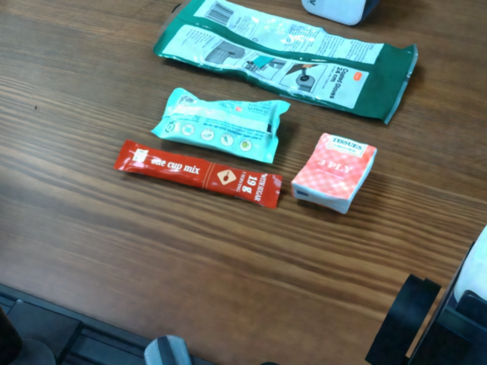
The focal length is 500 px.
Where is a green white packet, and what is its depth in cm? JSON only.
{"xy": [202, 35], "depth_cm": 60.9}
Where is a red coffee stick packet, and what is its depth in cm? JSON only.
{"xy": [232, 181], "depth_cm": 45.0}
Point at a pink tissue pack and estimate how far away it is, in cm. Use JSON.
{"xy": [328, 186], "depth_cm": 42.2}
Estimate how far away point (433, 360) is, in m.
0.179
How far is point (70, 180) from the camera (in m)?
0.467
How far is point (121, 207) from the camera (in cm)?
44.4
